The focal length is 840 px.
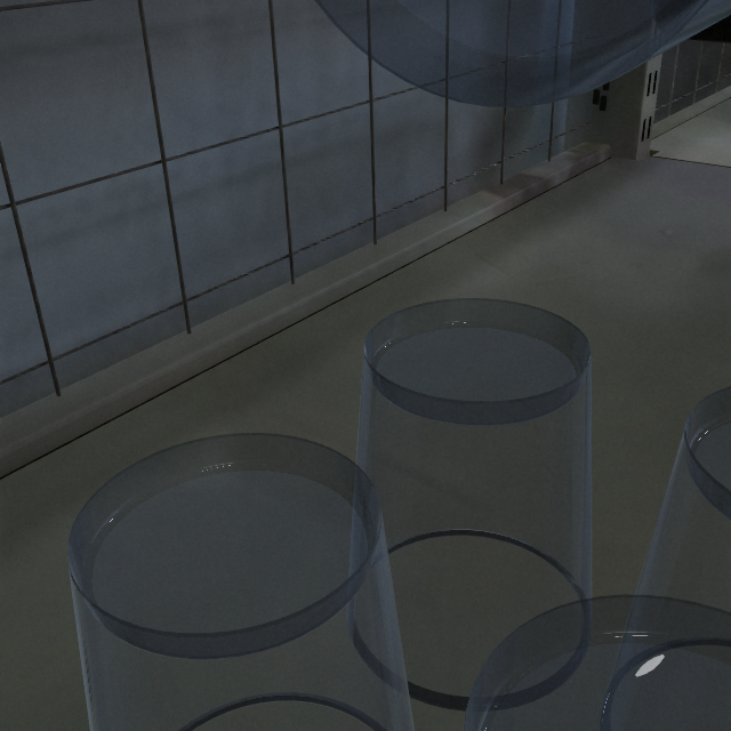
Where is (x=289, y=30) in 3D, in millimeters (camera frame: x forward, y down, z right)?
(428, -170, -39)

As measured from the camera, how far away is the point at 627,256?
46.7 centimetres

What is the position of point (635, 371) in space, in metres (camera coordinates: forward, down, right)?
(0.353, 0.003, 0.113)

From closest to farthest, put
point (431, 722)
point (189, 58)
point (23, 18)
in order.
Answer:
1. point (431, 722)
2. point (23, 18)
3. point (189, 58)

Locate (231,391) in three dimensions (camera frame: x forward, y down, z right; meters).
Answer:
(0.350, 0.011, -0.056)

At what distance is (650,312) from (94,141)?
265mm

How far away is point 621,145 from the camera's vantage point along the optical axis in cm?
64.2

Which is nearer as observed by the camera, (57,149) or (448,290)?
(57,149)

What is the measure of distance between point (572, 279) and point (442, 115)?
6.86 inches

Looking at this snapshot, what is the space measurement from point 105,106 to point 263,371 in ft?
0.429

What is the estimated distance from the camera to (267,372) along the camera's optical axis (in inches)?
14.29

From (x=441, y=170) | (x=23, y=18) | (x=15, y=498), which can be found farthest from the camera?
(x=441, y=170)

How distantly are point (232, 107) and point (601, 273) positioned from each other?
208 millimetres

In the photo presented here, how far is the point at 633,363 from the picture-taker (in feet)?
1.178

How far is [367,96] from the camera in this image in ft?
1.605

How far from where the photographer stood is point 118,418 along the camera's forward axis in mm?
334

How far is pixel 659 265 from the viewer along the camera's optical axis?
1.489 feet

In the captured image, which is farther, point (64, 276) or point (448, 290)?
point (448, 290)

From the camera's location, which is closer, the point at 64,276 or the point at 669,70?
the point at 64,276

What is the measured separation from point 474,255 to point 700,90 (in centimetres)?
60.0

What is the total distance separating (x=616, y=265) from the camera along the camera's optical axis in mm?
456

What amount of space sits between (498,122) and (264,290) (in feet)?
0.823

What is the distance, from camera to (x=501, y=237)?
501 mm
